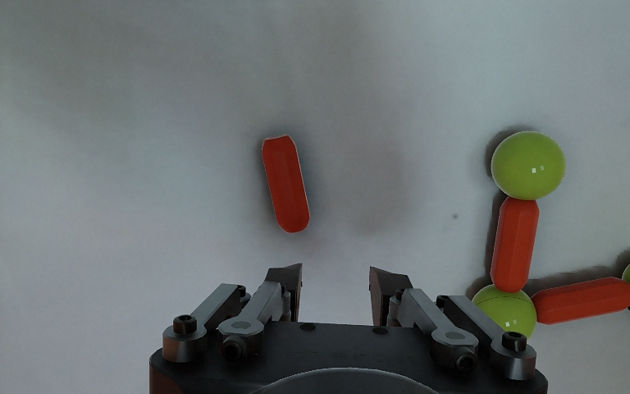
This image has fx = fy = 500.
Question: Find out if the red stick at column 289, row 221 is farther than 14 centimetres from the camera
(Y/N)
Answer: Y

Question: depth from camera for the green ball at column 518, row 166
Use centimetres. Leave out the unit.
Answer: 23.6

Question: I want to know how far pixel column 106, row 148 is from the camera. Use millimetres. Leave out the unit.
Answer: 264

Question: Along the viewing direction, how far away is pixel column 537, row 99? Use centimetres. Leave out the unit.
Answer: 25.8

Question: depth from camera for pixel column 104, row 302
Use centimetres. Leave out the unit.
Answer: 28.8

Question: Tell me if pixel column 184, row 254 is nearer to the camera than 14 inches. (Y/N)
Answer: Y

